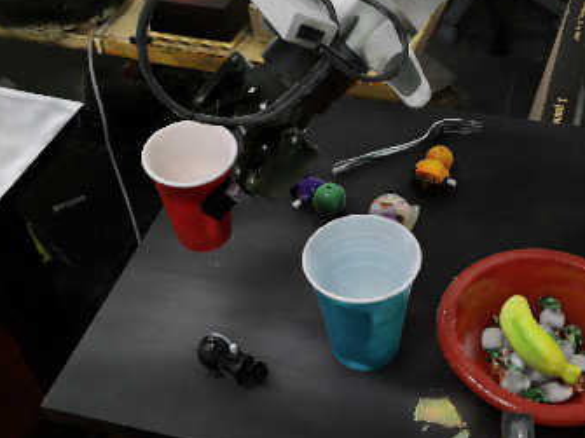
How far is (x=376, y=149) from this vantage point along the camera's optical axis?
2.972ft

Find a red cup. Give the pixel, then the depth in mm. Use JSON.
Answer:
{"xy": [177, 163], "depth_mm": 688}

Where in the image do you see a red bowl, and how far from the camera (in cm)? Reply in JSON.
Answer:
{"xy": [460, 316], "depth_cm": 67.1}

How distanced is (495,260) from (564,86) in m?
0.487

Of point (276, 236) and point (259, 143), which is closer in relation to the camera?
point (259, 143)

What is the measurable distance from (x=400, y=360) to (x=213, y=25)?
1.776 ft

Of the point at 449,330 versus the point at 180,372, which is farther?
the point at 180,372

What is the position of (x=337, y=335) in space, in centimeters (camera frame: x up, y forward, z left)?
(-9.9, 65.6, -3.8)

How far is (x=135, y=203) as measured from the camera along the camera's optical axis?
1.970 metres

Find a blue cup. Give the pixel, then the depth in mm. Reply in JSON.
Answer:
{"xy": [357, 292], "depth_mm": 709}

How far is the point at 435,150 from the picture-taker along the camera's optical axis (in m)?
0.851

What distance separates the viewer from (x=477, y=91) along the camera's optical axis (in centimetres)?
217.8

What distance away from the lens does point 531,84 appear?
218.1cm

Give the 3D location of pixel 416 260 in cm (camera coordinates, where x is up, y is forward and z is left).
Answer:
(-3.4, 62.1, -9.9)

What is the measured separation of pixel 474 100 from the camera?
2.151 m

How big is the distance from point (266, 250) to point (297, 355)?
13.7 centimetres

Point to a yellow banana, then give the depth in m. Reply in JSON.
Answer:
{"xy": [523, 328], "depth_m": 0.650}

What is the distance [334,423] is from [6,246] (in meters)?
0.668

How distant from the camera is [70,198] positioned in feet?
6.574

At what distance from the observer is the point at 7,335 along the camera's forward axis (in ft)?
5.595
